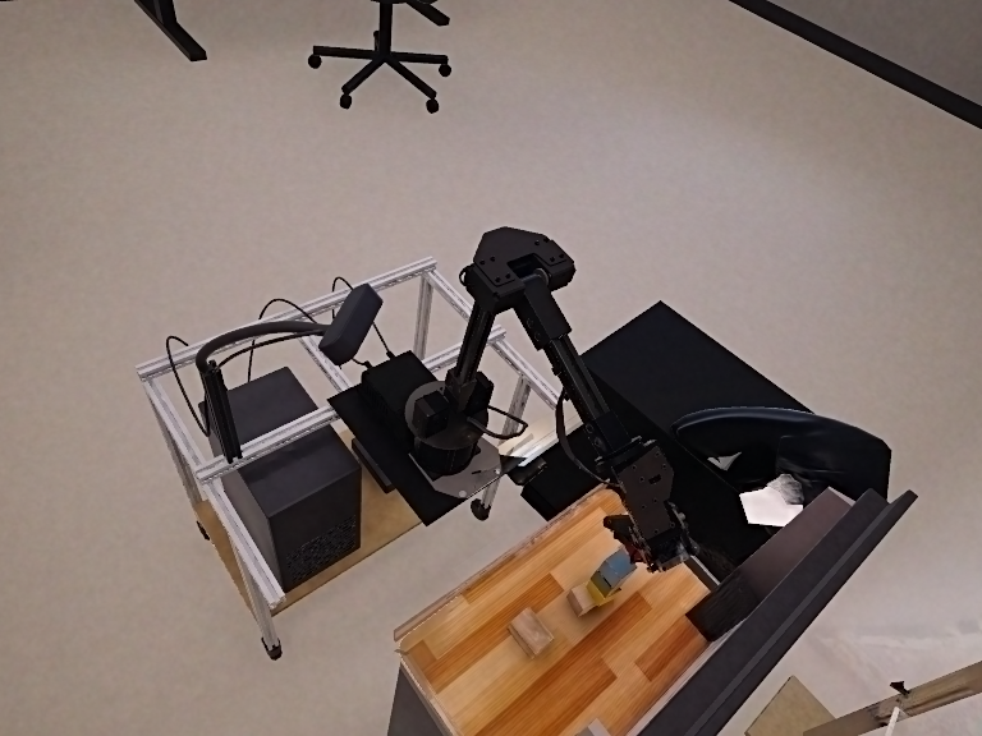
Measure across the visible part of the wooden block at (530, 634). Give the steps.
Physical span ≈ 5.0 cm
Opposite edges: (516, 617), (543, 650)
Apparent span = √((543 − 516)² + (650 − 617)²) = 43 px
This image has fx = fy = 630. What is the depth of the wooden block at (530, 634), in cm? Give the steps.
Depth = focal length × physical span / apparent span = 630 × 5.0 / 43 = 73.3 cm
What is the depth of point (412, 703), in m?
0.825
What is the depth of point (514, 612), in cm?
81.5
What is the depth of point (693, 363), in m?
1.208
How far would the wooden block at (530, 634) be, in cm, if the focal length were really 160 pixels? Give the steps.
Depth = focal length × physical span / apparent span = 160 × 5.0 / 43 = 18.6 cm
